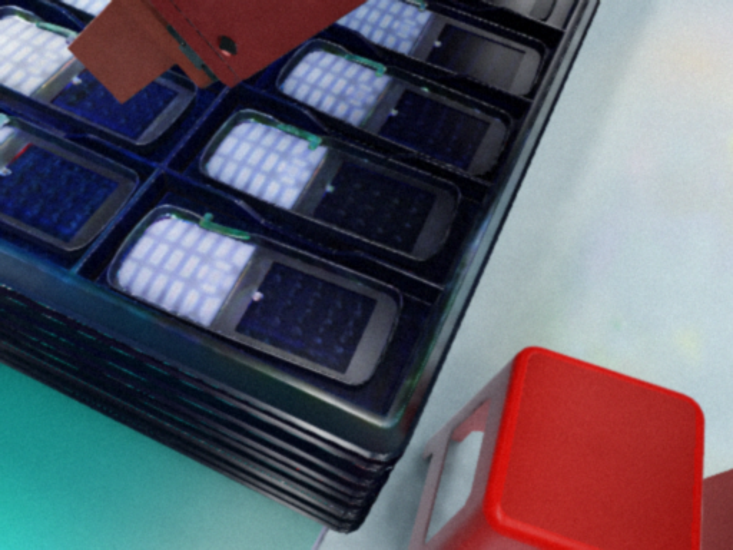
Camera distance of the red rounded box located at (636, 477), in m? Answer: About 0.809 meters.
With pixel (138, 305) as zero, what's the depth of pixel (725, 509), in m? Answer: About 0.736 meters.
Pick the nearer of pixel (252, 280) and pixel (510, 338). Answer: Pixel (252, 280).
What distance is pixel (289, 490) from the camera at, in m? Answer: About 0.377 meters.
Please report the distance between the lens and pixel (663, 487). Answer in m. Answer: About 0.807 meters.
